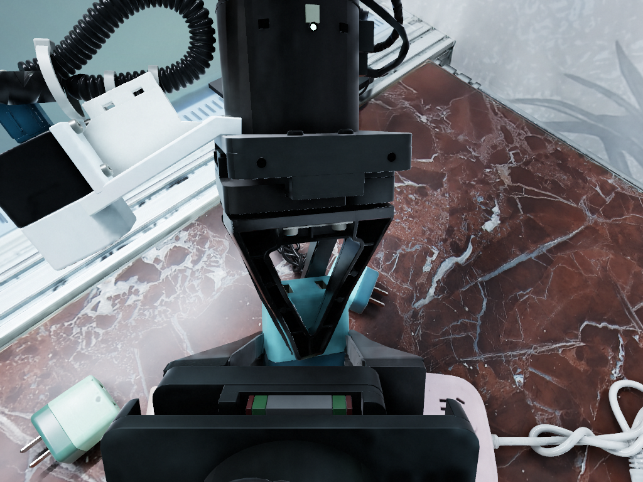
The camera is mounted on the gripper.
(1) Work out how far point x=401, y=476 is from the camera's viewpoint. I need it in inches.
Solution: 4.3
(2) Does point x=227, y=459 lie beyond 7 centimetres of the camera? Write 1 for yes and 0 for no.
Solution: 1
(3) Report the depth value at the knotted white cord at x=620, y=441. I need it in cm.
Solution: 33.7
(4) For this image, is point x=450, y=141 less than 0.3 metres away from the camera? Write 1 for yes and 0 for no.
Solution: 0
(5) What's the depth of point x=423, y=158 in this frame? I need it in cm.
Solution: 52.0
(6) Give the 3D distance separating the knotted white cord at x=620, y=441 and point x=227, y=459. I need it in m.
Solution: 0.378
